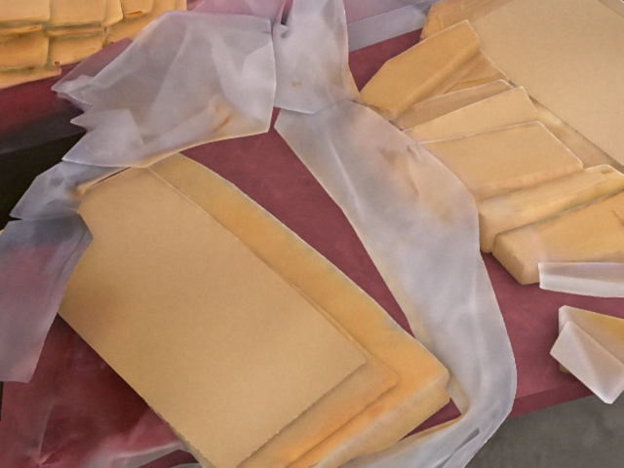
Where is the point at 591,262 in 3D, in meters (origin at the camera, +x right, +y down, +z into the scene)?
(0.421, 0.043, 1.879)

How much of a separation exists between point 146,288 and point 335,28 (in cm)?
59.0

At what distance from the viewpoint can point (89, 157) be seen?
2.09 m

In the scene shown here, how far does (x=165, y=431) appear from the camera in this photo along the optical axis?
5.769 feet

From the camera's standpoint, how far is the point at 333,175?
80.44 inches

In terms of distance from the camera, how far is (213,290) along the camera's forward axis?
1.85m

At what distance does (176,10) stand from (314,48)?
0.25 metres

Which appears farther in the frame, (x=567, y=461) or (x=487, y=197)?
(x=567, y=461)

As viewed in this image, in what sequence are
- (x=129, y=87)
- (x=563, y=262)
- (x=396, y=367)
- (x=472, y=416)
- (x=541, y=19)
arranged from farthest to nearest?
1. (x=541, y=19)
2. (x=129, y=87)
3. (x=563, y=262)
4. (x=396, y=367)
5. (x=472, y=416)

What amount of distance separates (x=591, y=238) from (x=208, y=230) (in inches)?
23.32

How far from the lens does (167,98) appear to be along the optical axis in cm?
217.5

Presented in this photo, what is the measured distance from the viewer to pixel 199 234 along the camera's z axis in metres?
1.95

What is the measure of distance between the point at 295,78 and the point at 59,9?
44.0 cm

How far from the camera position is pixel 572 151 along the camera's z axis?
204.3cm

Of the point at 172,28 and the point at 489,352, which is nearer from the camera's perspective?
the point at 489,352

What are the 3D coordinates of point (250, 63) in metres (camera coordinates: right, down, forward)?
(-0.108, -0.296, 2.172)

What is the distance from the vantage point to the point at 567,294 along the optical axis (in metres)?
1.88

